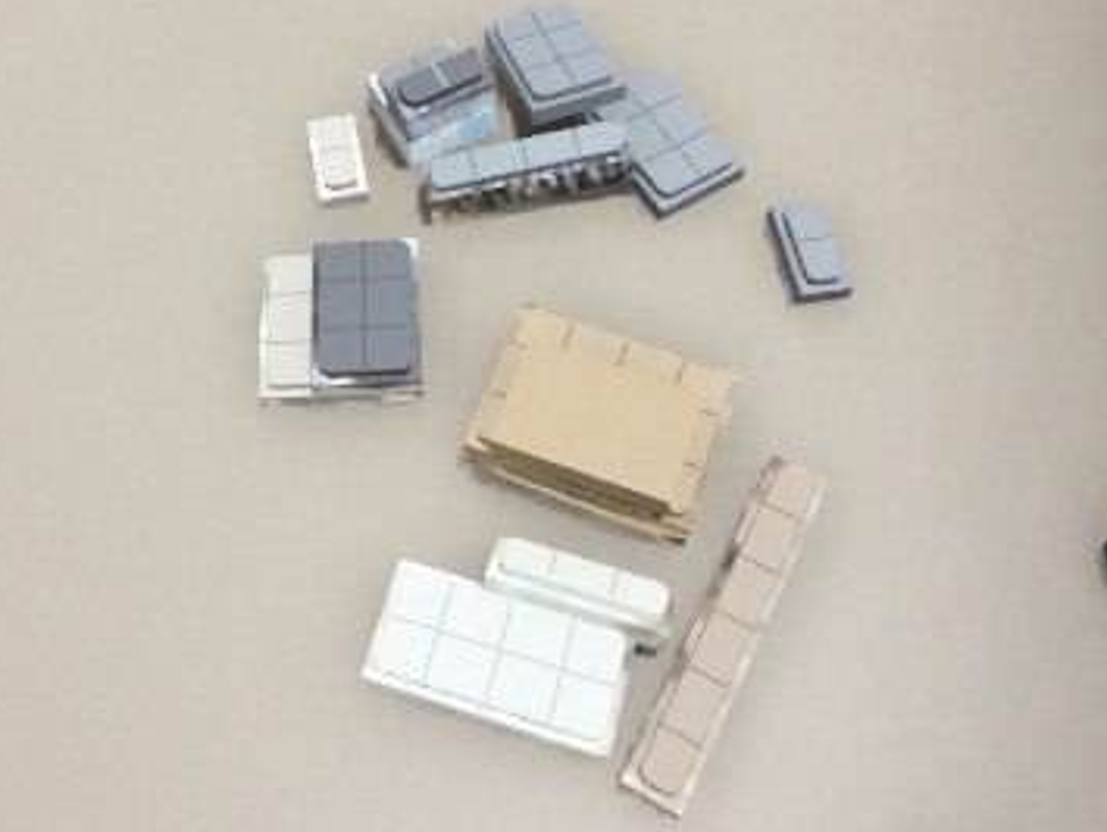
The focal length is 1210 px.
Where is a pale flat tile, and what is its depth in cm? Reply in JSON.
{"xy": [508, 639], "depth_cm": 15.2}
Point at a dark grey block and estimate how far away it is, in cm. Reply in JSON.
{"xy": [364, 361], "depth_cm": 17.0}
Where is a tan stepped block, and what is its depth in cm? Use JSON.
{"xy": [542, 411], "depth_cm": 15.9}
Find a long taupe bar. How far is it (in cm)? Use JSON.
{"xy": [752, 577], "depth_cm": 15.4}
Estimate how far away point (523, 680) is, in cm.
14.9
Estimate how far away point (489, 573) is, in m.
0.155
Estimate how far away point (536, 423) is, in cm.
15.8
